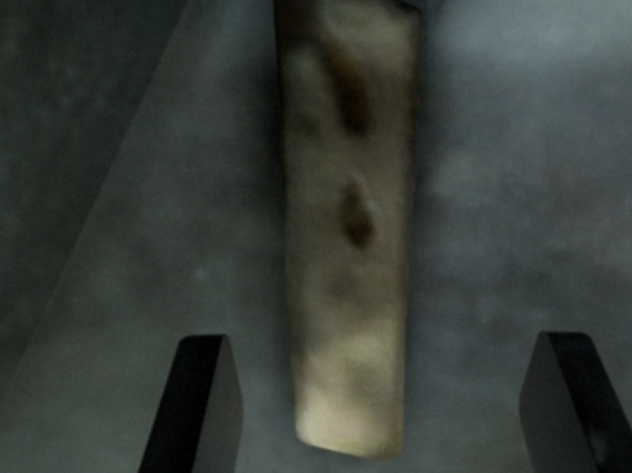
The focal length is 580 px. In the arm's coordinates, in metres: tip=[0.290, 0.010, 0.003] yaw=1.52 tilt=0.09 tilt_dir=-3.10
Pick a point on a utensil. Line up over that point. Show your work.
Utensil: at (330, 57)
Where the gripper would land: (375, 228)
Gap right in the picture ≈ -0.009 m
Gap up in the picture ≈ 0.039 m
Picture right, in the arm's axes = (cos(yaw), sin(yaw)) = (cos(1.52), sin(1.52)) = (0.051, 0.999)
Picture up, in the arm's axes = (-sin(yaw), cos(yaw)) = (-0.999, 0.051)
Move = gap right * picture right + gap up * picture up = -0.009 * (0.051, 0.999) + 0.039 * (-0.999, 0.051) = (-0.039, -0.007) m
Target = tip + move = (0.290, 0.010) + (-0.039, -0.007) = (0.251, 0.003) m
Length of the move = sqrt((-0.039)^2 + (-0.007)^2) = 0.040 m
Lined up before the move (within 0.02 m)? 0.040 >= 0.02, so no
